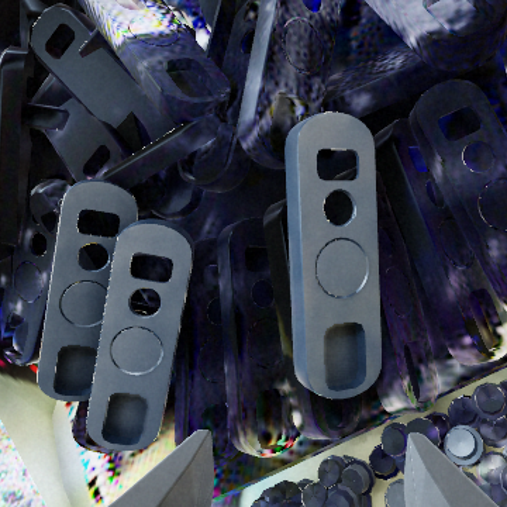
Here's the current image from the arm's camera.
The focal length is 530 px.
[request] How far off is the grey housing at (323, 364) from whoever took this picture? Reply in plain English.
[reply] Relative to the camera, the grey housing at (323, 364) sits at a depth of 166 millimetres.
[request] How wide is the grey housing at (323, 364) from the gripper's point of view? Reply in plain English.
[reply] The width across the grey housing at (323, 364) works out to 29 millimetres.
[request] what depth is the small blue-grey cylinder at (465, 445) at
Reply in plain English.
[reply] From the lens, the small blue-grey cylinder at (465, 445) is about 176 millimetres away.
